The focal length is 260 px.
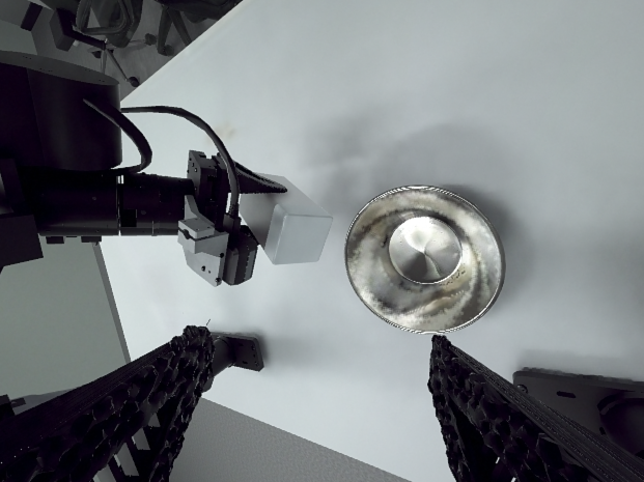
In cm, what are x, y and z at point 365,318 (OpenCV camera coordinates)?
(6.8, 12.2, 40.9)

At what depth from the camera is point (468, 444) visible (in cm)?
7.0

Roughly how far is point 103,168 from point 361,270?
284mm

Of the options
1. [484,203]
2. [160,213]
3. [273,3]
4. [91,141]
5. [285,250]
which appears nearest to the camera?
[91,141]

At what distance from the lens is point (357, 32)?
1.098 feet

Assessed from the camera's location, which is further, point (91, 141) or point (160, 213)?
point (160, 213)

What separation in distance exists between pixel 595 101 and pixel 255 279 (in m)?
0.518

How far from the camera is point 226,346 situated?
0.555 meters

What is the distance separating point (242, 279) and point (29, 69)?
0.587 ft

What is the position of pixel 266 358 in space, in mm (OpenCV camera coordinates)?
(-118, 246, 549)

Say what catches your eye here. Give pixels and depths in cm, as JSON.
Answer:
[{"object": "metal bowl", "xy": [400, 272], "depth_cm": 36.5}, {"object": "chair", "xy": [112, 20], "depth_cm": 119.1}, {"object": "rectangular box", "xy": [291, 237], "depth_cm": 26.3}]

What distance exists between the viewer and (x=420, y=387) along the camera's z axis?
38.4 centimetres

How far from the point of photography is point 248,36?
42.0cm

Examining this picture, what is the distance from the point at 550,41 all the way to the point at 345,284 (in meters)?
0.357

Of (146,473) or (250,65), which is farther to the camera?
(250,65)

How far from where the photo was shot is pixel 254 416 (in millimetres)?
610

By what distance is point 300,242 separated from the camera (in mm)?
271

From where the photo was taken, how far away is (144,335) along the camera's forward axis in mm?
833
